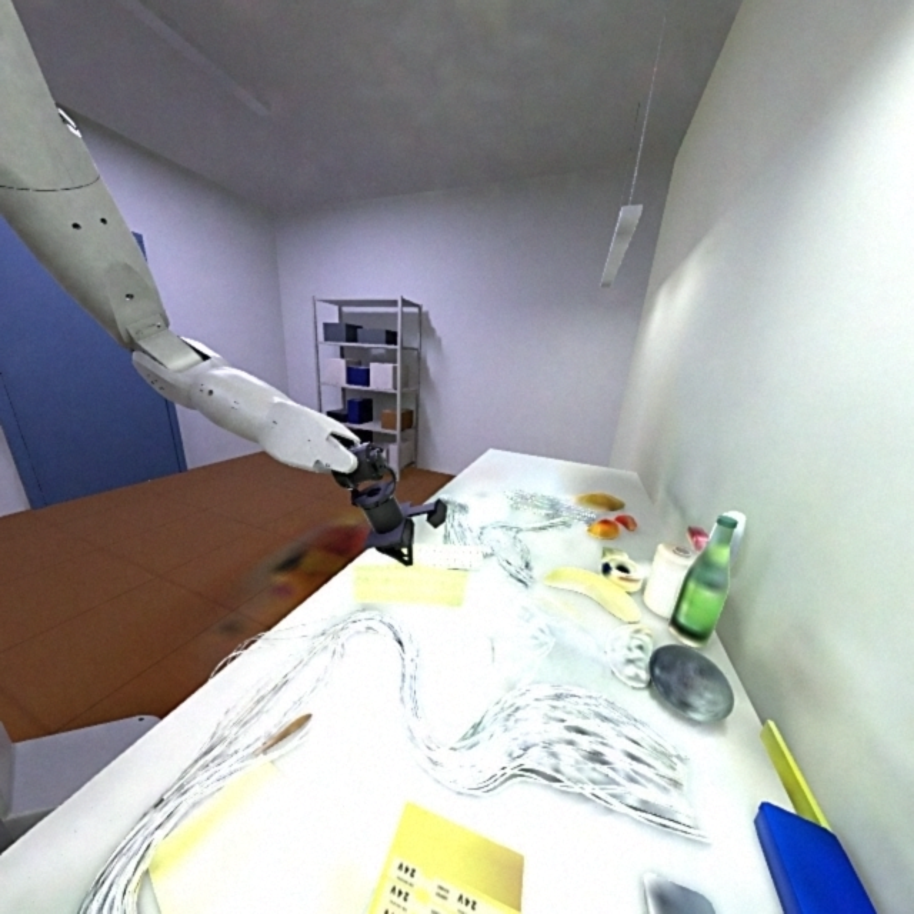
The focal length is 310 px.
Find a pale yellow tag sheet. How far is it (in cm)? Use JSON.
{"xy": [367, 580], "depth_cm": 61.3}
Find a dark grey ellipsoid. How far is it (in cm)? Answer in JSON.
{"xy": [694, 677], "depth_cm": 48.9}
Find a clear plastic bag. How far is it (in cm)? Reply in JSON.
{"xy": [521, 650], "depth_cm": 57.5}
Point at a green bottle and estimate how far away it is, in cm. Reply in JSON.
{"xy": [691, 604], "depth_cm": 62.4}
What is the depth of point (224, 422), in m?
0.51
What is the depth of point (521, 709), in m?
0.46
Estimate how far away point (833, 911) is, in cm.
30.5
